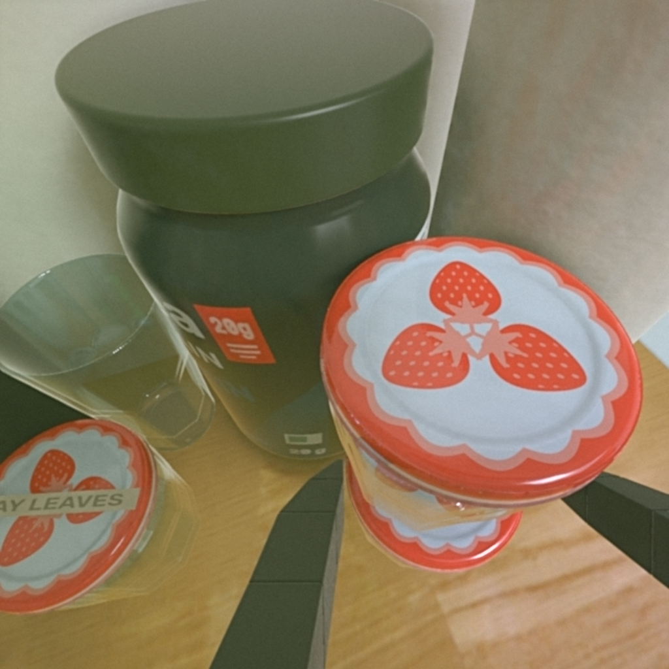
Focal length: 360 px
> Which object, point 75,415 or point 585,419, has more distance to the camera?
Point 75,415
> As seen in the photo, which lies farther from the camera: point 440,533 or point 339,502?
Point 440,533
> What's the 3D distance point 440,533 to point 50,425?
0.223 metres
